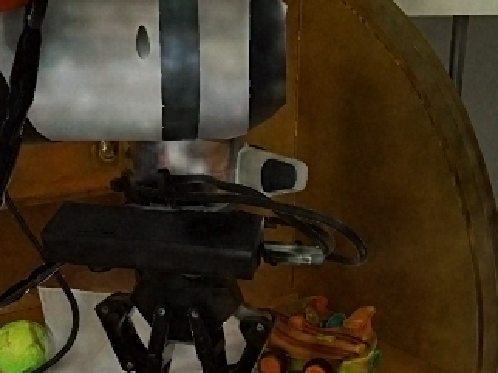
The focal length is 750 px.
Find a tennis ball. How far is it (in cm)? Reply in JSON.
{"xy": [25, 347], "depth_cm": 64.4}
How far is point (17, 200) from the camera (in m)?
0.699
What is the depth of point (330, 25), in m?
0.733
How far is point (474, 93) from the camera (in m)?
1.389
